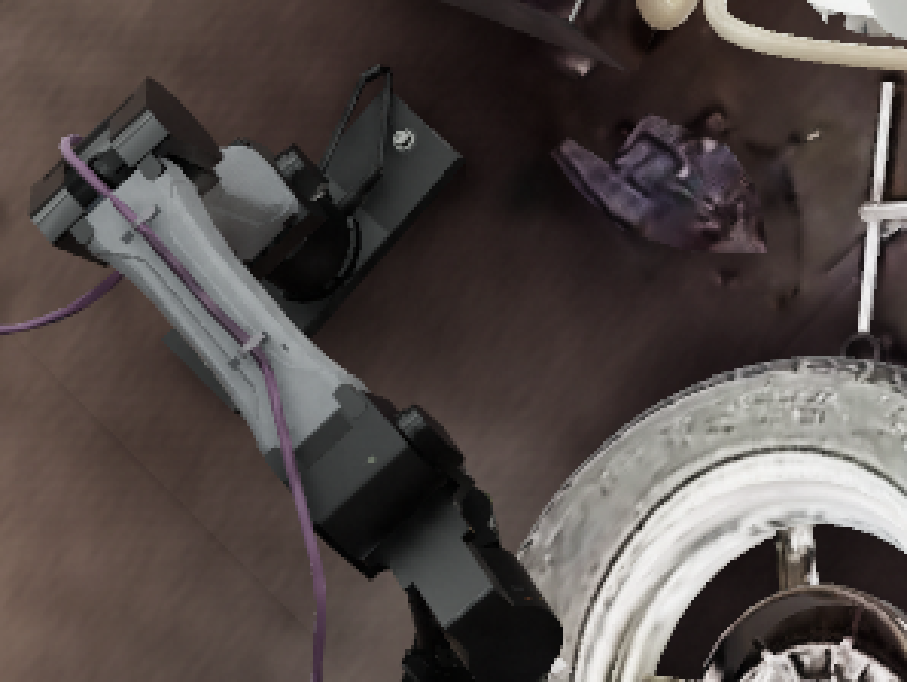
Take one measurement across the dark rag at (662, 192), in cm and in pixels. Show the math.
True size ≈ 7.0 cm
Opposite edges: (644, 237), (689, 131)
Size in the image = sqrt((689 - 644)^2 + (237 - 131)^2) = 115 px
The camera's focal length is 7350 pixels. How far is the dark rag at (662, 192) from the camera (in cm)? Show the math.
Distance = focal length * true size / size in the image = 7350 * 7.0 / 115 = 447.4 cm
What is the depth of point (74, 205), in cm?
405.1
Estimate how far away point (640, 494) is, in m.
4.246
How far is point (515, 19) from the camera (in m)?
4.456
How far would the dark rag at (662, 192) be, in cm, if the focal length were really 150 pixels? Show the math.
Distance = focal length * true size / size in the image = 150 * 7.0 / 115 = 9.1 cm
